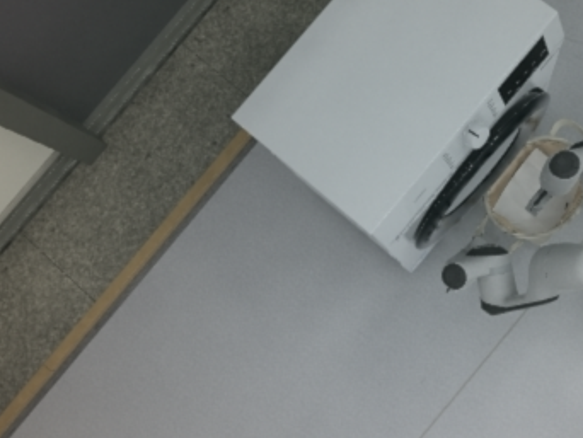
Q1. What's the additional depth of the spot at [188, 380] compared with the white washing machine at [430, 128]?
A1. about 0.90m

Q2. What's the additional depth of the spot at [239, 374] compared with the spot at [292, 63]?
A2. about 0.78m

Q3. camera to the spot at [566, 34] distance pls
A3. about 2.35m

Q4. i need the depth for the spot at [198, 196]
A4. about 2.45m

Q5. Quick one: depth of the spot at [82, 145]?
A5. about 2.42m

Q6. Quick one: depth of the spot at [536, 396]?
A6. about 2.22m

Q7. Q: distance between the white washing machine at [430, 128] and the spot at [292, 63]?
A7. about 0.33m

